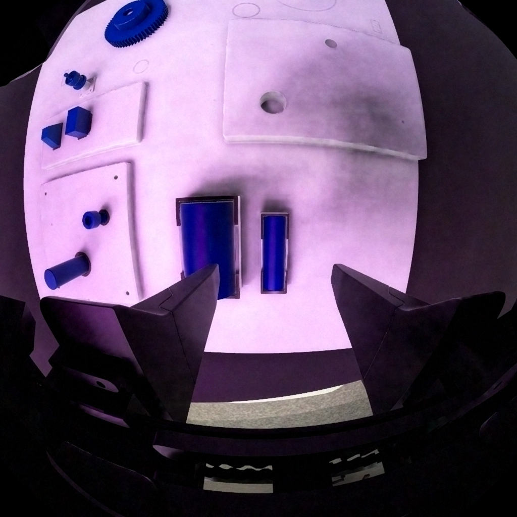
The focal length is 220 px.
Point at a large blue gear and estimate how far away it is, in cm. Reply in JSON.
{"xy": [145, 32], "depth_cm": 10.1}
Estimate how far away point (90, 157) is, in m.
0.136
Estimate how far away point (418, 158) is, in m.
0.131
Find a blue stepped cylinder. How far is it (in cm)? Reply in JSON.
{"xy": [81, 80], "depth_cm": 10.2}
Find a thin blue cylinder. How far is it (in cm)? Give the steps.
Location: (270, 246)
Edges: (274, 216), (274, 290)
Size in pixels = 290 - 216 = 74 px
Physical size: about 4.9 cm
Depth = focal length * physical size / size in pixels = 220 * 4.9 / 74 = 14.6 cm
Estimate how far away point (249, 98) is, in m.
0.118
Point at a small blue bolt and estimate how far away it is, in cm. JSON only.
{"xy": [94, 217], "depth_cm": 12.4}
